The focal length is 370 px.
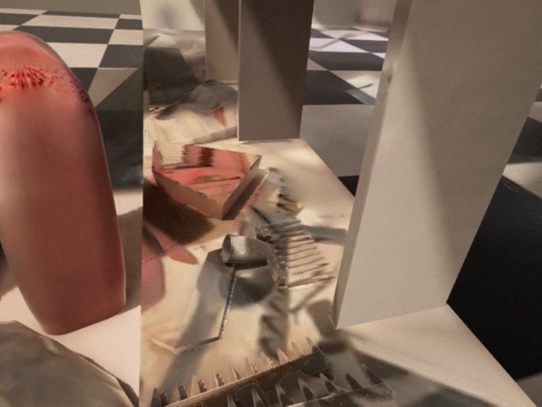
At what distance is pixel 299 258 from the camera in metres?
0.395

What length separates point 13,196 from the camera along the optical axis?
28.8 centimetres

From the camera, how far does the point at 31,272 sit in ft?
1.062

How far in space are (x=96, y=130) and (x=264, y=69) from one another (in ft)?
1.243

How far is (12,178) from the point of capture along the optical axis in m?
0.281

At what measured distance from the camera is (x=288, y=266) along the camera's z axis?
1.255 feet

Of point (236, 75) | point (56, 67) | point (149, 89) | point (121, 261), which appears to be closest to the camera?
point (56, 67)

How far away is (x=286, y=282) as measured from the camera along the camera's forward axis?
365mm

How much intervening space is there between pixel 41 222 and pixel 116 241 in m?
0.068

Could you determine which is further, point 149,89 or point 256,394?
point 149,89

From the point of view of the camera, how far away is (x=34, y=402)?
254 millimetres

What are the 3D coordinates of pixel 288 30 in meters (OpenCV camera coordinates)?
(0.028, -0.278, 0.601)

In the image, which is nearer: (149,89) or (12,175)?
(12,175)

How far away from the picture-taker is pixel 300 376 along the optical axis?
263 millimetres

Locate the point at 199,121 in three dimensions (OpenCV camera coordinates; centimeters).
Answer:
(-12.2, -14.0, 64.1)

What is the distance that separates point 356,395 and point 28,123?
288 mm

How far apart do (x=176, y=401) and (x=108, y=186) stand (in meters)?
0.186
